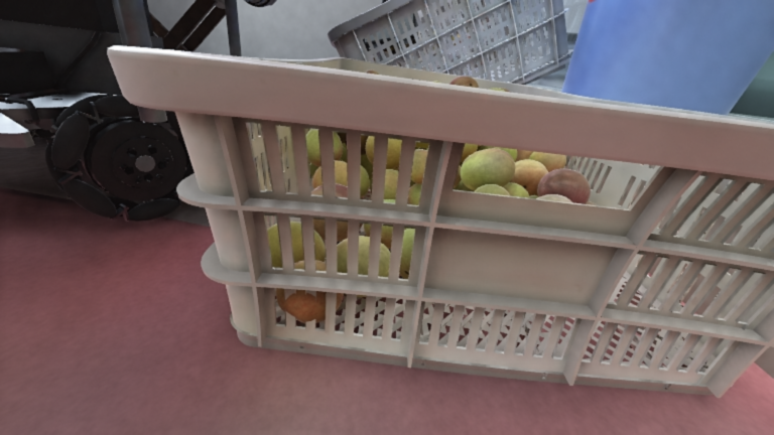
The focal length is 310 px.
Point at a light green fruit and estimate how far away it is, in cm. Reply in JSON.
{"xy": [482, 160], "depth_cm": 34.7}
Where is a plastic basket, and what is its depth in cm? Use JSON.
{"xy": [572, 251], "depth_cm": 18.3}
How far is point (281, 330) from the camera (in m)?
0.215
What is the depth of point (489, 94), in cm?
11.5
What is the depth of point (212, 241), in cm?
33.7
